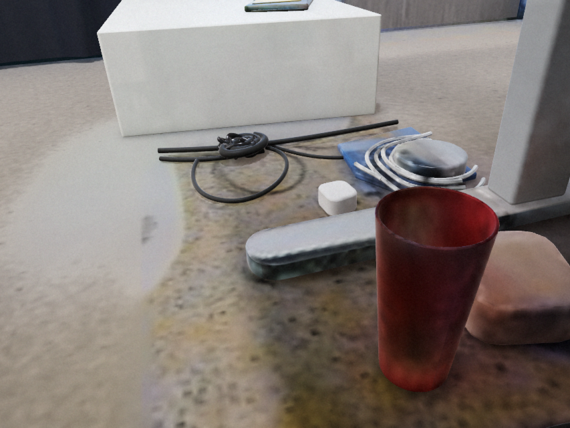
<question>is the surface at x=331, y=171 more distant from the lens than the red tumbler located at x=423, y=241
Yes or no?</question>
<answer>yes</answer>
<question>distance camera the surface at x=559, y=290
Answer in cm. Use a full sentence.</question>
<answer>The camera's distance to the surface at x=559, y=290 comes out to 39.2 centimeters.</answer>
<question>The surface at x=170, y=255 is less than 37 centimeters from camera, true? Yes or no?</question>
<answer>no</answer>
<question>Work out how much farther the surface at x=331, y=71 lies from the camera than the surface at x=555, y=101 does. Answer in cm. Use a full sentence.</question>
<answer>The front-to-back separation from the surface at x=555, y=101 back to the surface at x=331, y=71 is 38.7 centimeters.</answer>
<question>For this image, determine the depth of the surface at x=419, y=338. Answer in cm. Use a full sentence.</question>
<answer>Judging by eye, the surface at x=419, y=338 is 32.6 centimeters from the camera.</answer>
